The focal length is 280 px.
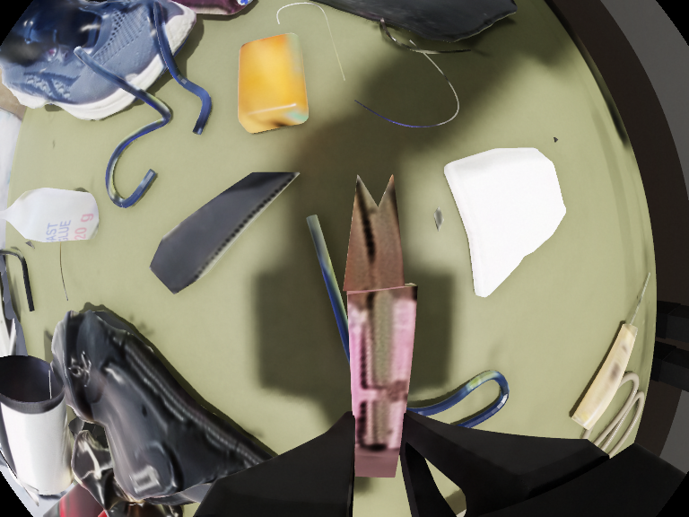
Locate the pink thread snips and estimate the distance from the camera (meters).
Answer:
(376, 330), 0.085 meters

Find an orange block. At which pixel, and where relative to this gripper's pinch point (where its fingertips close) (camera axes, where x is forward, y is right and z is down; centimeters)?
(278,88), offset (3.8, -4.9, -15.8)

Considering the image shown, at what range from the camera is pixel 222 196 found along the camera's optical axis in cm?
15.1

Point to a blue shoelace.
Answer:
[322, 246]

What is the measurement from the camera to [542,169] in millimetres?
143

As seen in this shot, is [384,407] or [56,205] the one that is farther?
[56,205]

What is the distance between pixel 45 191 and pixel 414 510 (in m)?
0.262

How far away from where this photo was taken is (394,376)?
8.5 cm

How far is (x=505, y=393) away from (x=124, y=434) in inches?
10.06

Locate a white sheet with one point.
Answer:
(526, 183)

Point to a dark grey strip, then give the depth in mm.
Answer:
[174,258], 151 mm

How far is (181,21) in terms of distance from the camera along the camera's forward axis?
0.404ft

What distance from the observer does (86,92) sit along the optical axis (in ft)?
0.416

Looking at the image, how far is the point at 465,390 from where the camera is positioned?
0.479ft

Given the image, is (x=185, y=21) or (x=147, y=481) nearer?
(x=147, y=481)

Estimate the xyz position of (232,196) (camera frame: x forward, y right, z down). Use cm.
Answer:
(15.1, -6.5, -3.6)

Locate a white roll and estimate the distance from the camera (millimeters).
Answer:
[56, 389], 129 millimeters

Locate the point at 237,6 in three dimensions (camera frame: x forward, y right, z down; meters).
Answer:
(0.141, -0.083, -0.194)

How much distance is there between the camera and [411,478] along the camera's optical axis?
68 mm

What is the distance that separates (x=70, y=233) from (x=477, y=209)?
0.268 metres

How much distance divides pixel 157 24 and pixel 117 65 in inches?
1.78

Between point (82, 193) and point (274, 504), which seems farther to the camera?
point (82, 193)

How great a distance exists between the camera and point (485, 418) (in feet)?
0.476
